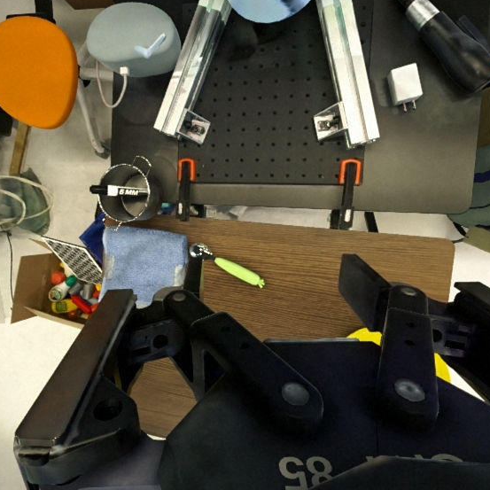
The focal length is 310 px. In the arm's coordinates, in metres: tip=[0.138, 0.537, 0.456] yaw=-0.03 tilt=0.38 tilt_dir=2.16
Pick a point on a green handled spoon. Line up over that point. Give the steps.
Green handled spoon: at (245, 272)
Going straight down, the gripper lands at: (282, 234)
Gap right in the image ≈ -0.067 m
Gap up in the image ≈ -0.067 m
Image right, in the arm's axes = (cos(yaw), sin(yaw)) = (cos(-0.03), sin(-0.03)) = (1.000, -0.030)
Image up, in the arm's axes = (-sin(yaw), cos(yaw)) = (0.030, 1.000)
Move = gap right * image right + gap up * image up = -0.067 * (1.000, -0.030) + (-0.067) * (0.030, 1.000) = (-0.069, -0.065) m
Target = tip + move = (0.138, 0.537) + (-0.069, -0.065) = (0.069, 0.472) m
Distance to move = sqrt((-0.069)^2 + (-0.065)^2) = 0.095 m
Already lined up (within 0.02 m)? 0.095 >= 0.02, so no
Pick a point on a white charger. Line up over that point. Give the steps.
White charger: at (409, 86)
Going straight down, the gripper lands at: (282, 234)
Gap right in the image ≈ 0.186 m
Gap up in the image ≈ 0.217 m
Image right, in the arm's axes = (cos(yaw), sin(yaw)) = (cos(-0.03), sin(-0.03)) = (1.000, -0.030)
Image up, in the arm's axes = (-sin(yaw), cos(yaw)) = (0.030, 1.000)
Move = gap right * image right + gap up * image up = 0.186 * (1.000, -0.030) + 0.217 * (0.030, 1.000) = (0.193, 0.211) m
Target = tip + move = (0.138, 0.537) + (0.193, 0.211) = (0.331, 0.748) m
Distance to move = sqrt(0.193^2 + 0.211^2) = 0.286 m
Already lined up (within 0.02 m)? 0.286 >= 0.02, so no
